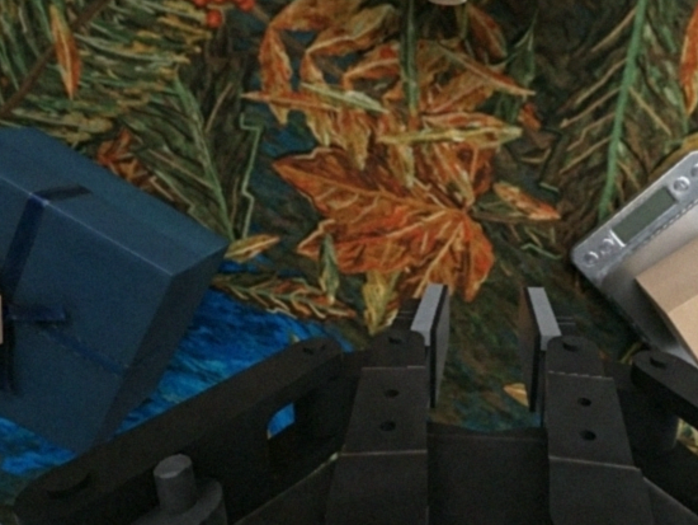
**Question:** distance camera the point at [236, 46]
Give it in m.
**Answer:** Roughly 0.327 m.

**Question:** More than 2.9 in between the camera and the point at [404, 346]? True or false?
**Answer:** True.

